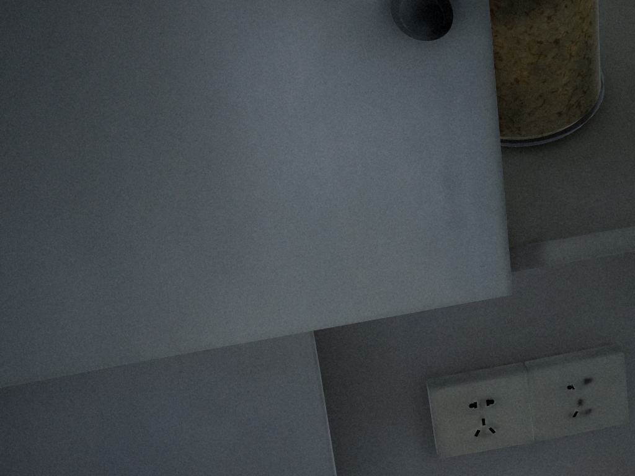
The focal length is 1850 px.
Input: Between the white wall sockets seen at (492, 423) and the surface at (247, 465), which is further from where the shot was taken? Return JSON.
Output: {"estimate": "white wall sockets seen at (492, 423)"}
Input: What distance is the surface at (244, 204) from the camera at? (in centimeters) Return JSON.
Output: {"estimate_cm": 93.8}
Input: What's the depth to the surface at (36, 357)? (in centimeters) Return JSON.
Output: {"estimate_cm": 98.3}
